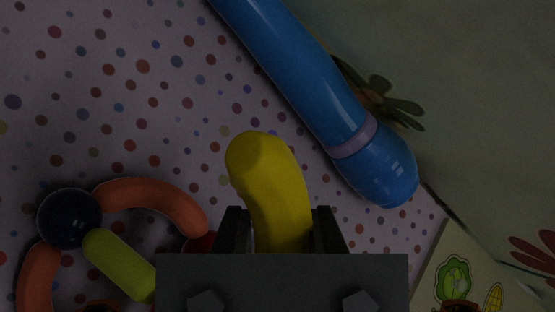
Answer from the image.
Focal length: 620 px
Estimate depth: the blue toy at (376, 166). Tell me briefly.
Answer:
44.1 cm or so.
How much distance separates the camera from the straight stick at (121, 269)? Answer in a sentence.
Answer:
Its depth is about 31.6 cm.
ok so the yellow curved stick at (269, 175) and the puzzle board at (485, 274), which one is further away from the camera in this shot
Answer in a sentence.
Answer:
The puzzle board is the more distant one.
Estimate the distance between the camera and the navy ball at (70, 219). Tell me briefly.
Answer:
32.8 cm from the camera.
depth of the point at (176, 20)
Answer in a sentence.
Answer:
I'd say 39.2 cm.
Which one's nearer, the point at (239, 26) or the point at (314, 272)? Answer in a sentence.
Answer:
The point at (314, 272) is in front.
